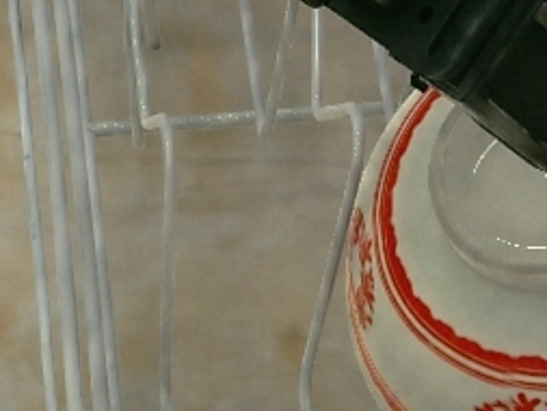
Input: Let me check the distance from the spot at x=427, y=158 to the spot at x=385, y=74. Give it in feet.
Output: 0.4
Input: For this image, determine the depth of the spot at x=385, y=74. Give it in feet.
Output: 4.0
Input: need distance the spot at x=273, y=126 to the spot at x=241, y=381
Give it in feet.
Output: 0.2
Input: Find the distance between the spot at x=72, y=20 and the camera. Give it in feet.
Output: 4.0
